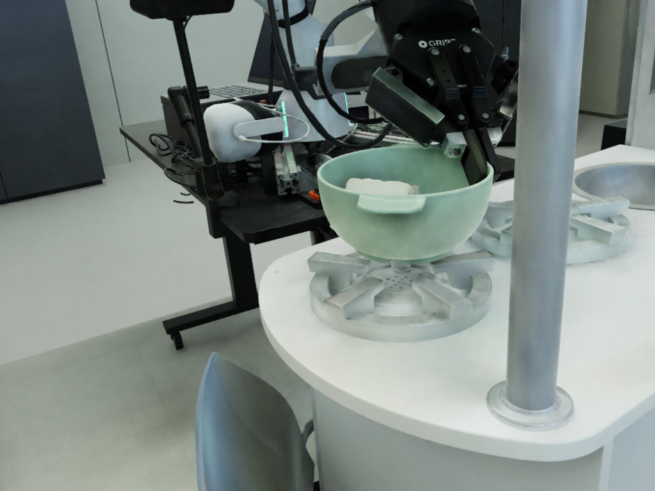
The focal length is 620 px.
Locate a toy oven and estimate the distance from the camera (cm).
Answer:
(317, 452), 62.7 cm

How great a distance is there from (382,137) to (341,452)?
0.293 metres

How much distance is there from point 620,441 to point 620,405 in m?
0.027

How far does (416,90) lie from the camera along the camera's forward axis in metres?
0.459

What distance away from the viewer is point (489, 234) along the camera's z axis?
1.706ft

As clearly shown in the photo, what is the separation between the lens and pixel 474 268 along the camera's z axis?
0.453 metres

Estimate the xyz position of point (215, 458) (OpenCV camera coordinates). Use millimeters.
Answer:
(-84, 161, 473)

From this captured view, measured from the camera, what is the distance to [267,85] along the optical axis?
66.62 inches

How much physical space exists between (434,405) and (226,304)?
1.945 m

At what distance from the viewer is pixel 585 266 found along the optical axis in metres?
0.482

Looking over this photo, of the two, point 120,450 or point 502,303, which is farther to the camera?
point 120,450

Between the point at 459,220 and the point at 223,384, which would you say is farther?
the point at 223,384

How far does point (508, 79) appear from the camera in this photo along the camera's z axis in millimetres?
465

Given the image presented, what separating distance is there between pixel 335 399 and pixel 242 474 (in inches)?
7.03

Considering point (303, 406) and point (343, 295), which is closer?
point (343, 295)

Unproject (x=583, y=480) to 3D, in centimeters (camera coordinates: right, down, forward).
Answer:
(13.9, 12.7, 33.9)

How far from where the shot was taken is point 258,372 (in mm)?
1988

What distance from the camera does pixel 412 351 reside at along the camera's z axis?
1.276 ft
